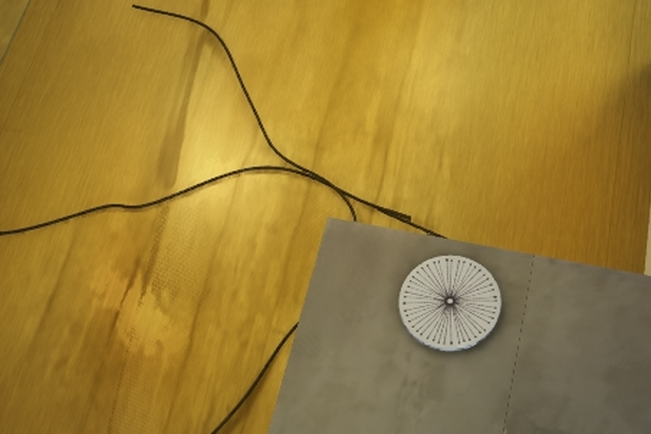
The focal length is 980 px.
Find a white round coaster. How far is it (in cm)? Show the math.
Location: (466, 291)
Edge pixels: (399, 303), (501, 303)
Size in pixels = 501 - 399 = 102 px
Physical size ≈ 10.4 cm
Depth = focal length × physical size / size in pixels = 980 × 10.4 / 102 = 99.9 cm
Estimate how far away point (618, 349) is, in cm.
98.2
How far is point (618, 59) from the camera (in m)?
2.071
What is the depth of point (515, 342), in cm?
98.5
